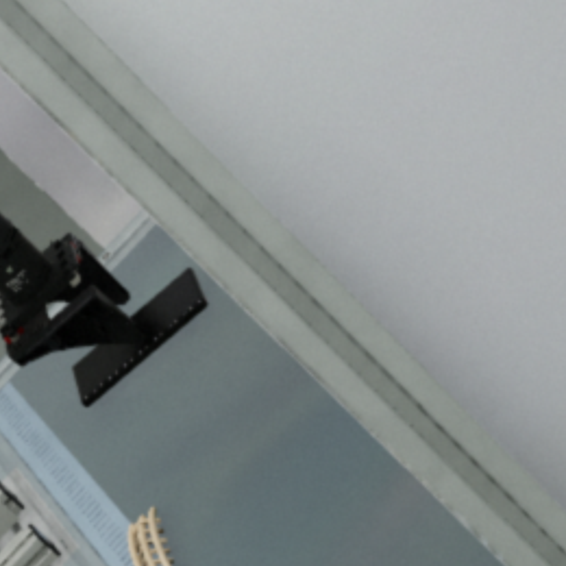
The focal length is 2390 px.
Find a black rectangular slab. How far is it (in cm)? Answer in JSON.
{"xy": [173, 312], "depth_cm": 229.6}
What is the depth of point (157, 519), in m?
2.078
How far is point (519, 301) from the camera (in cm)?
124.4
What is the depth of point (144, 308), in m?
2.343
